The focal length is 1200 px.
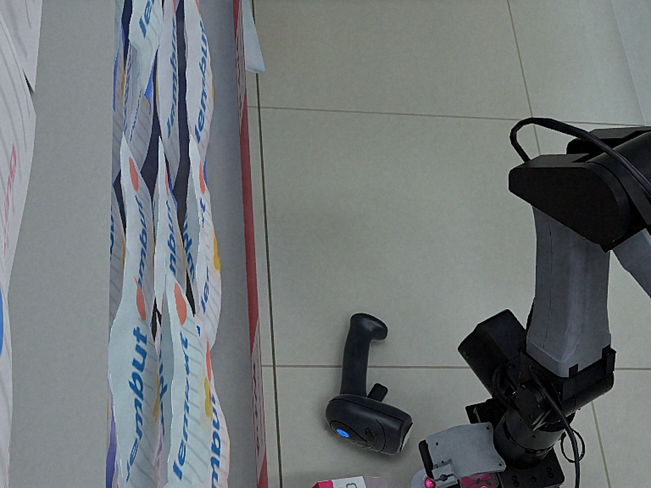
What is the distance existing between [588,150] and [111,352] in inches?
27.78

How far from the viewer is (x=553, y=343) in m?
1.053

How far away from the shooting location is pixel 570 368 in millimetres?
1054

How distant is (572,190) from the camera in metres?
0.914

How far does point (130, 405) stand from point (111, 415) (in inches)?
1.75

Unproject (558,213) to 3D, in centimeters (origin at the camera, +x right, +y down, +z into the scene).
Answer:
(18.2, -2.4, 94.1)

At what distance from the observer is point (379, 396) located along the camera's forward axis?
1428 mm

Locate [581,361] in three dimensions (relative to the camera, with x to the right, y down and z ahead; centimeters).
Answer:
(22.5, 10.3, 105.9)

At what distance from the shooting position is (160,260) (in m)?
0.486

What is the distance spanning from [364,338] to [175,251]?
974mm

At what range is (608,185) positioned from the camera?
0.877 meters

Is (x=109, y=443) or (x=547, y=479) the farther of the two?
(x=547, y=479)

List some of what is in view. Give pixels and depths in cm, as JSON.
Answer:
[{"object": "black handheld barcode scanner", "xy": [379, 422], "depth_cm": 137.7}]

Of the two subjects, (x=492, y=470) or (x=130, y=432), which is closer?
(x=130, y=432)

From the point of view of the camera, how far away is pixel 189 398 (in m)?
0.387

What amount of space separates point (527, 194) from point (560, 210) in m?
0.038

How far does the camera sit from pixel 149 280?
0.510 m
